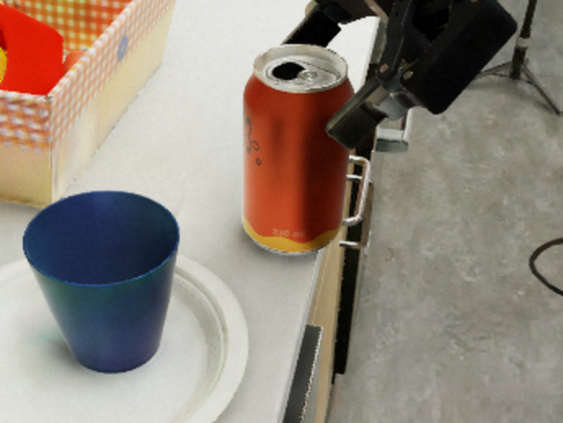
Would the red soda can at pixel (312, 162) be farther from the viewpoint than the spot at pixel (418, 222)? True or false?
False
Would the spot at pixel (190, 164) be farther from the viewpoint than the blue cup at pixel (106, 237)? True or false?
True
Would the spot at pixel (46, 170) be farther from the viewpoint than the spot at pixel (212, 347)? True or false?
True
